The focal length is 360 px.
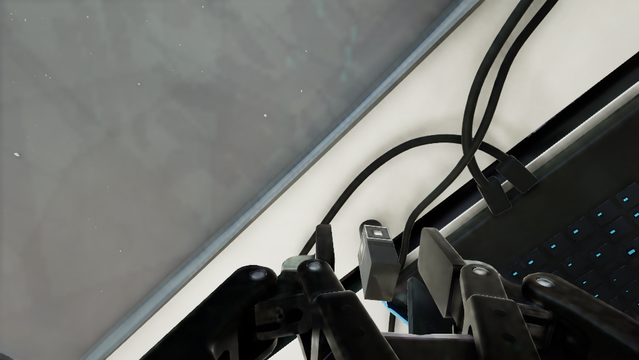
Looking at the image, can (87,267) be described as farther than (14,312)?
No

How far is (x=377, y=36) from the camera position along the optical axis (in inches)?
9.51

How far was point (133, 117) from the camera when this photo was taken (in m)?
0.265

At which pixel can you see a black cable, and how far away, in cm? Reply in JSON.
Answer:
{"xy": [501, 79], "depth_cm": 22.5}

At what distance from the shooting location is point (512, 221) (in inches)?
10.58

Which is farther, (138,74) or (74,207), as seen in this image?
(74,207)

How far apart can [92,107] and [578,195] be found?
1.162 feet

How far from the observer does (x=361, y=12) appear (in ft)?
0.772

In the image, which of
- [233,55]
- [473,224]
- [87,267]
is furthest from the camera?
[87,267]

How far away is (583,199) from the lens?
0.856 ft

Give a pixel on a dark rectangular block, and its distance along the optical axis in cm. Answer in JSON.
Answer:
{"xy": [380, 282], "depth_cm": 24.9}

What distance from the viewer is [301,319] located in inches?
4.61

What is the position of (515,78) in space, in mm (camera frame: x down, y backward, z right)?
(-71, -256, 138)

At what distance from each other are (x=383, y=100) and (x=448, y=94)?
0.152ft

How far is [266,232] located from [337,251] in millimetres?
64

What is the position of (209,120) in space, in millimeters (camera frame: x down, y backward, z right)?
(-43, -266, -80)

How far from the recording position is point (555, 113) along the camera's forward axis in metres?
0.267

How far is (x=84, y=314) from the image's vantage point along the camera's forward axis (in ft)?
1.133

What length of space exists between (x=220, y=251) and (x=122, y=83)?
0.464 ft
